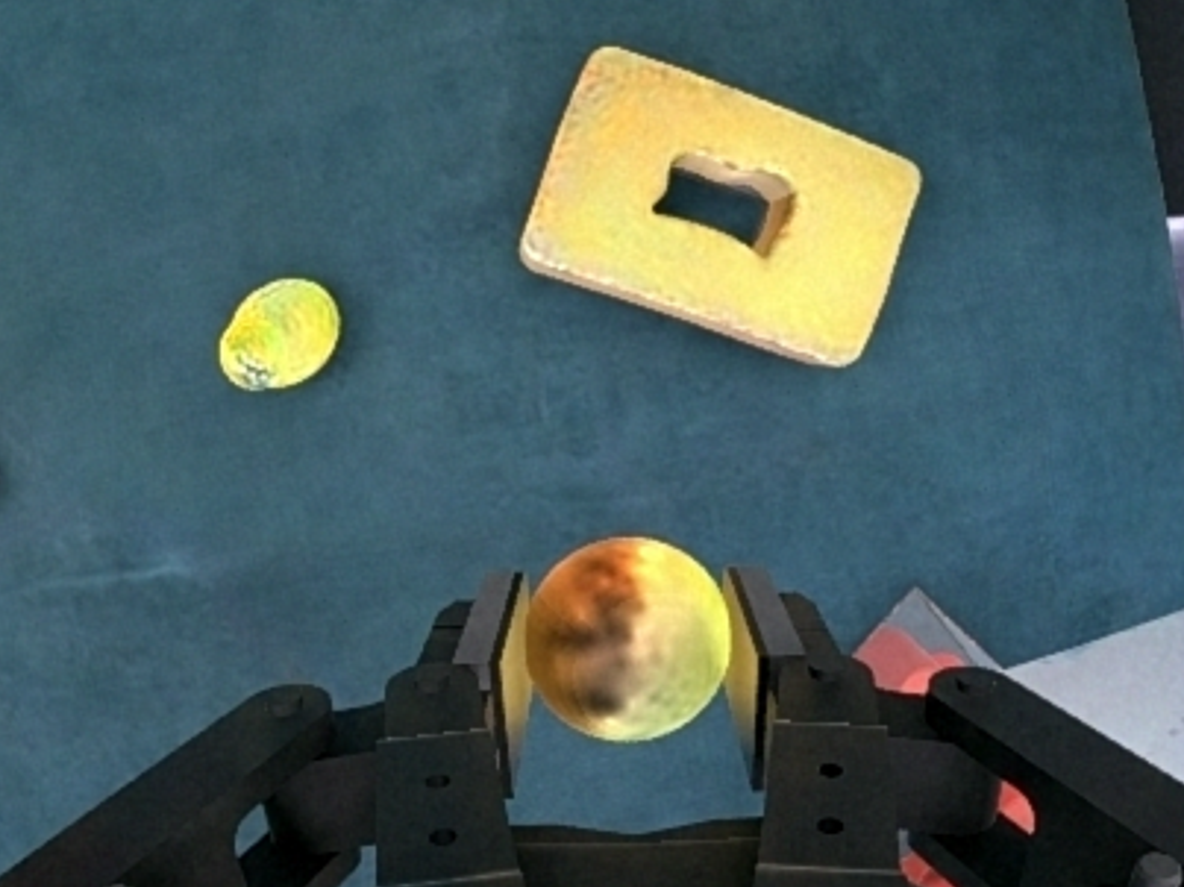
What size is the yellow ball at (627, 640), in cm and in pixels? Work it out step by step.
Physical span ~ 3.2 cm
Edge pixels: (627, 538), (627, 739)
Span in the image = 739 - 538 = 201 px
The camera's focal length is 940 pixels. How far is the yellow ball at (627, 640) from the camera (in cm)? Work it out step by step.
Distance from the camera = focal length * physical span / span in the image = 940 * 3.2 / 201 = 15.0 cm
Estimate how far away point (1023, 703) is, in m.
0.107
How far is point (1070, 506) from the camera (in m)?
0.342
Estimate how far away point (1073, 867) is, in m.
0.090
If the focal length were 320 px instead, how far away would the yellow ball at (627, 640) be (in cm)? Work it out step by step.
Distance from the camera = focal length * physical span / span in the image = 320 * 3.2 / 201 = 5.1 cm
